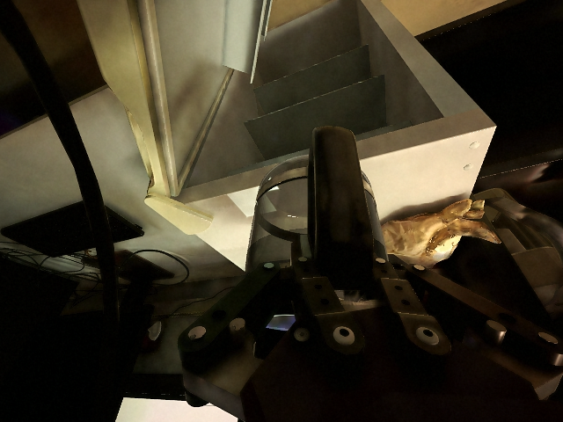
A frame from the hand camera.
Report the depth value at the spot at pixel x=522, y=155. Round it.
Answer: The camera is 71 cm from the spot at pixel x=522, y=155.
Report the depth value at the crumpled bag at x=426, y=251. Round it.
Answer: The camera is 34 cm from the crumpled bag at x=426, y=251.
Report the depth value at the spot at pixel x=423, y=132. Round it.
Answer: The camera is 27 cm from the spot at pixel x=423, y=132.
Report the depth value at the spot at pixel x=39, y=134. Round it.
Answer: The camera is 45 cm from the spot at pixel x=39, y=134.
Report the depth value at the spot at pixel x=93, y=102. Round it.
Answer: The camera is 39 cm from the spot at pixel x=93, y=102.
